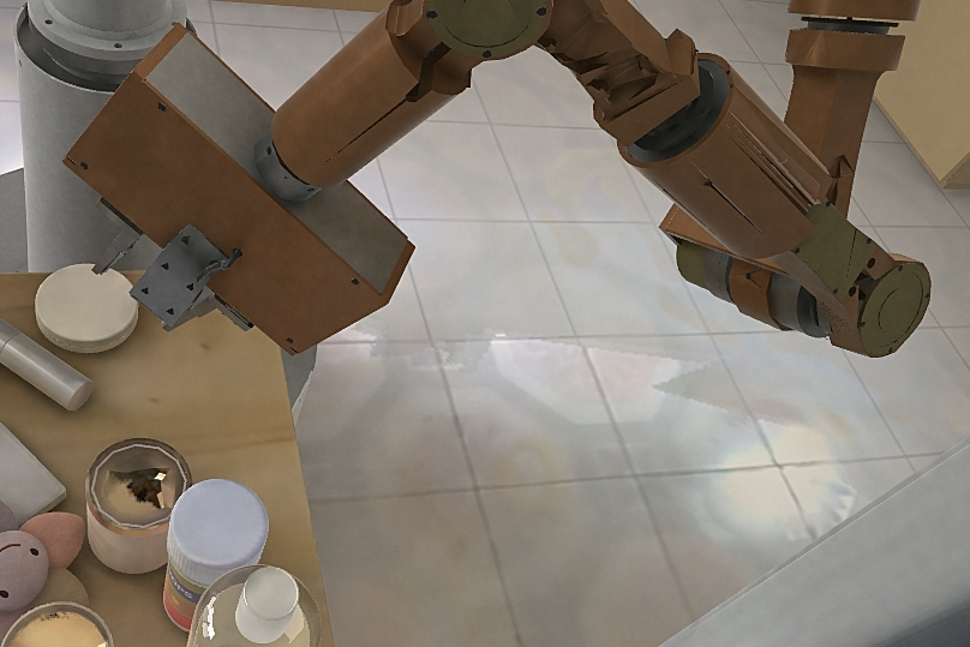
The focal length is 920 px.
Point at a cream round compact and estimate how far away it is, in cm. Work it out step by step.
Position in the image: (66, 313)
Endpoints: (34, 308), (137, 308)
Size in the image = 137 - 34 = 103 px
True size ≈ 7.3 cm
Depth = focal length * true size / size in the image = 920 * 7.3 / 103 = 65.2 cm
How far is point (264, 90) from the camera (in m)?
1.994
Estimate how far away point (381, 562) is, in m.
1.402
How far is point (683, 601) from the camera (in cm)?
147.6
